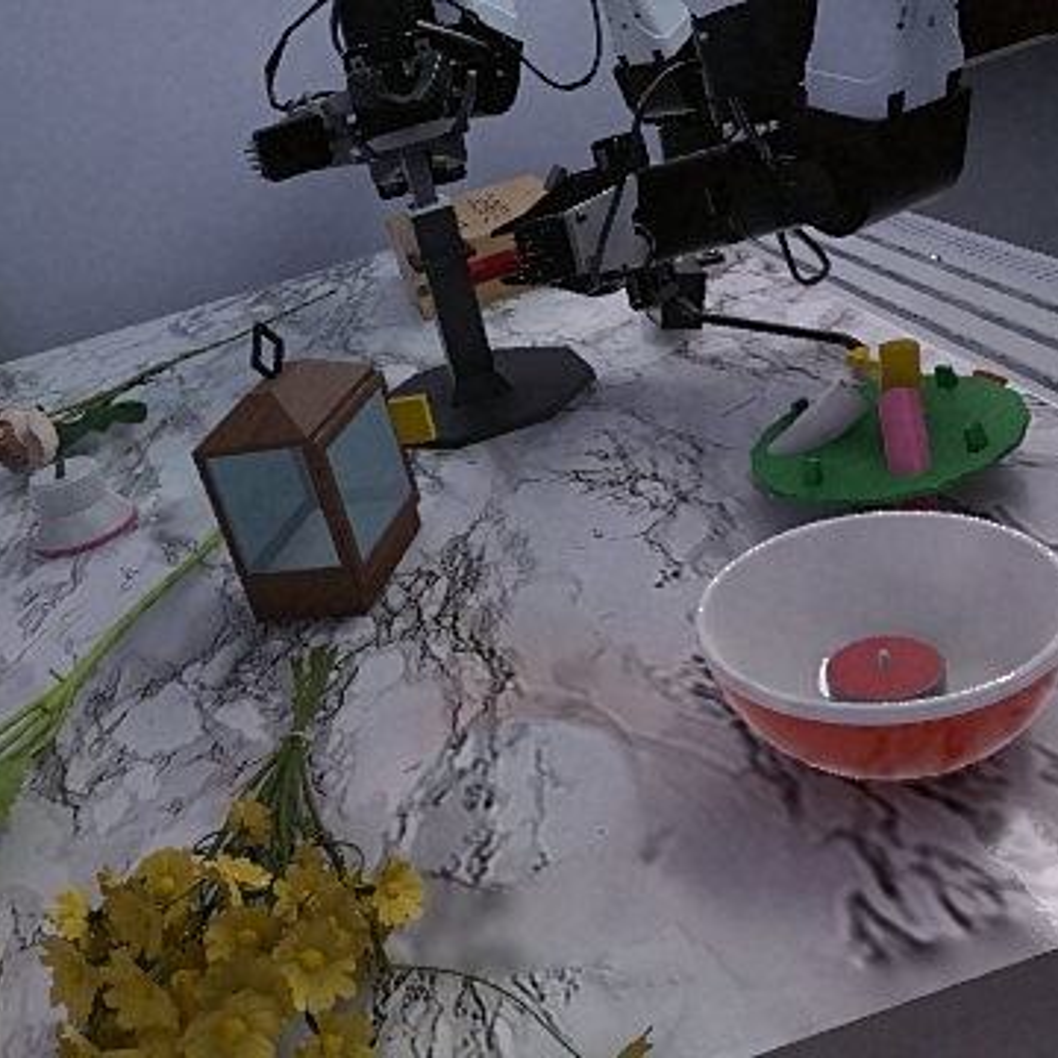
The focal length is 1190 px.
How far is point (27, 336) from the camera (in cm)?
135.5
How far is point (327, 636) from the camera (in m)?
0.571
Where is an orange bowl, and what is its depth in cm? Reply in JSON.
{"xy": [956, 580], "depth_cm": 42.3}
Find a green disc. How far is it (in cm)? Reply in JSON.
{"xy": [900, 454], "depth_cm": 51.4}
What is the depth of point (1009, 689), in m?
0.337
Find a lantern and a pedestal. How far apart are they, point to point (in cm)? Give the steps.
Lantern: pixel (274, 471), depth ≈ 55.2 cm
Pedestal: pixel (509, 389), depth ≈ 78.6 cm
Gap across the image ≈ 13.4 cm
Depth gap = 78.6 − 55.2 = 23.4 cm
Straight-line distance = √(gap across the image² + depth gap²) = √(13.4² + 23.4²) = 27.0 cm
